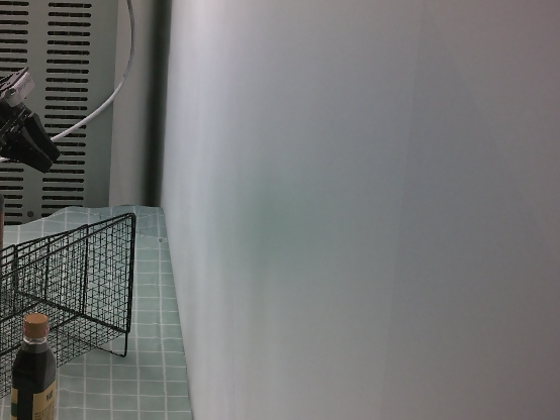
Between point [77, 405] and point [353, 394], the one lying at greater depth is point [77, 405].
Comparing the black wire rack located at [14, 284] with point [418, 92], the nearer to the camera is point [418, 92].
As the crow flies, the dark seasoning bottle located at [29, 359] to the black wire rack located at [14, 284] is 0.55 meters.
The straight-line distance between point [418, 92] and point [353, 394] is 0.36 meters.
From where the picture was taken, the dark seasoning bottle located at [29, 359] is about 3.09 meters away.
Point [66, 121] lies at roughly 4.01 meters from the camera.
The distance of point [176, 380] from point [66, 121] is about 0.70 meters.
